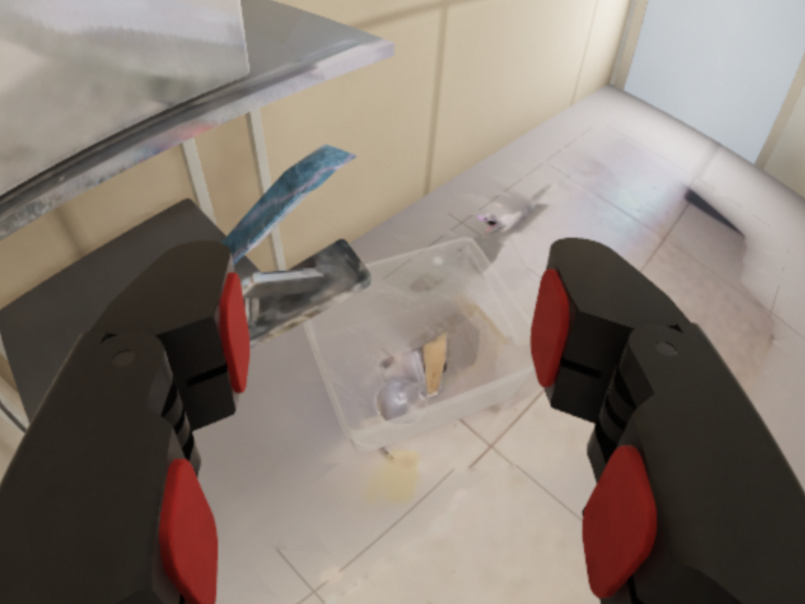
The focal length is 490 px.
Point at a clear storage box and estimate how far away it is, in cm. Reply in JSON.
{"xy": [365, 338], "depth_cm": 132.6}
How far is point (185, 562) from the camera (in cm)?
7.5
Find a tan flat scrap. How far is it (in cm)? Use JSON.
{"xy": [438, 354], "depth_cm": 126.1}
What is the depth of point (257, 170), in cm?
110.2
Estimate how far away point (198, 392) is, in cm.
13.3
